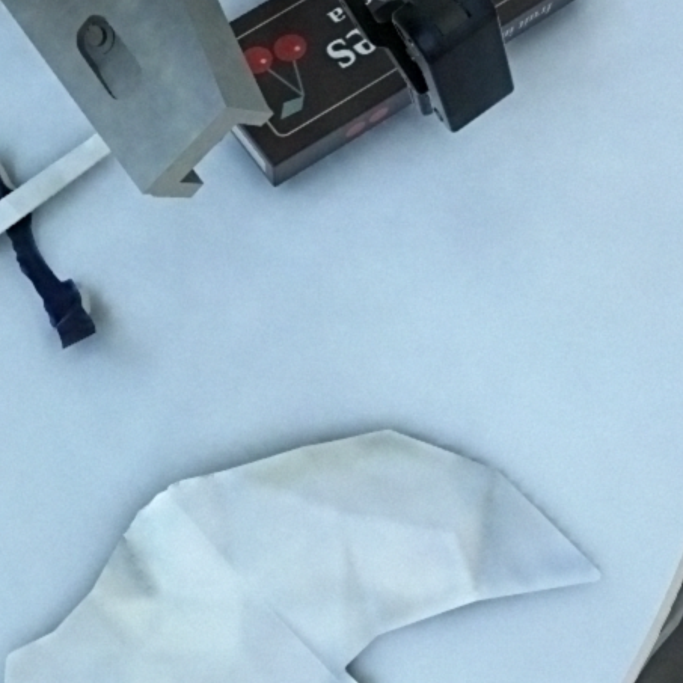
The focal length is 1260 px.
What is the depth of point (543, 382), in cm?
45.8
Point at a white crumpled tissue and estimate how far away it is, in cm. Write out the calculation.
Location: (389, 545)
Edges: (7, 655), (535, 508)
Size in pixels = sqrt((535 - 7)^2 + (655 - 508)^2) = 548 px
Physical size: about 18.1 cm
Depth = focal length * physical size / size in pixels = 1260 * 18.1 / 548 = 41.6 cm
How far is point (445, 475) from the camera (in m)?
0.43
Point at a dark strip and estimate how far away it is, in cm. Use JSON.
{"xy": [68, 318], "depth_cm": 45.0}
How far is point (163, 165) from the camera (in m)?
0.31
